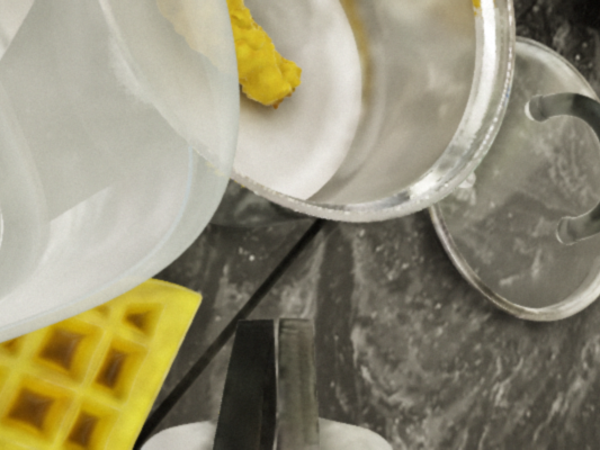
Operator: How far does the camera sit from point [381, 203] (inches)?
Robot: 10.5 inches from the camera.
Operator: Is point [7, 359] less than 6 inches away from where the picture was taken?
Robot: No
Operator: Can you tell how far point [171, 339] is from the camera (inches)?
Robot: The camera is 10.9 inches from point [171, 339].
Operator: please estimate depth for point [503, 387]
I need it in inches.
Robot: Estimated at 16.1 inches.
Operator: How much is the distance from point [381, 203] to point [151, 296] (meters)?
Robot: They're about 0.092 meters apart.
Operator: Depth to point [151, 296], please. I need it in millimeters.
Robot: That's 277 millimeters.
